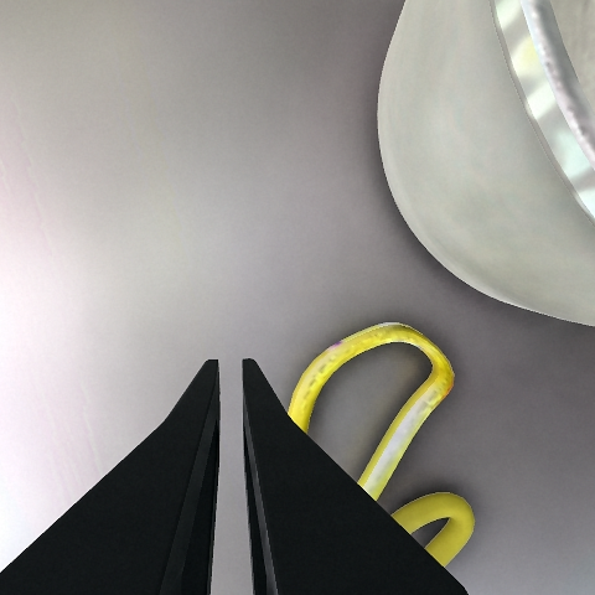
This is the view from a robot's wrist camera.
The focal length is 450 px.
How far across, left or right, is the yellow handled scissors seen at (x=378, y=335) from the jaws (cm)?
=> right by 5.4 cm
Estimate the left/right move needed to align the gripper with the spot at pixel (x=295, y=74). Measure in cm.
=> right by 2.6 cm
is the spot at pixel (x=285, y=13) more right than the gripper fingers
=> yep
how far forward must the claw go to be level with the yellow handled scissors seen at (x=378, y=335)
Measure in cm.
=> approx. 4.3 cm
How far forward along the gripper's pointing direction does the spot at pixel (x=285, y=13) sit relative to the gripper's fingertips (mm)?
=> approx. 117 mm
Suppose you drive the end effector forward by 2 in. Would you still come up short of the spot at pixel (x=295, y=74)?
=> yep
